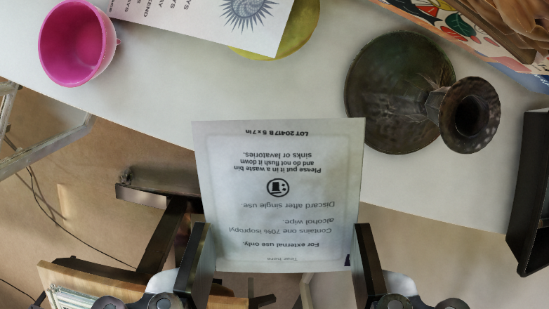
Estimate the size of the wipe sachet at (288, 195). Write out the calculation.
True size ≈ 6.4 cm
Edge pixels: (201, 197), (360, 194)
Size in the image = sqrt((360 - 201)^2 + (197 - 194)^2) = 159 px
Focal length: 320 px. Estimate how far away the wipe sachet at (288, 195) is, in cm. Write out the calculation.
Distance from the camera = focal length * true size / size in the image = 320 * 6.4 / 159 = 12.9 cm
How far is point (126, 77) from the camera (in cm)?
21.2
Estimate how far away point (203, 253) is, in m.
0.113
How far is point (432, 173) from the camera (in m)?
0.247
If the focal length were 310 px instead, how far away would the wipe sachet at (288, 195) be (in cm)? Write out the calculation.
Distance from the camera = focal length * true size / size in the image = 310 * 6.4 / 159 = 12.5 cm
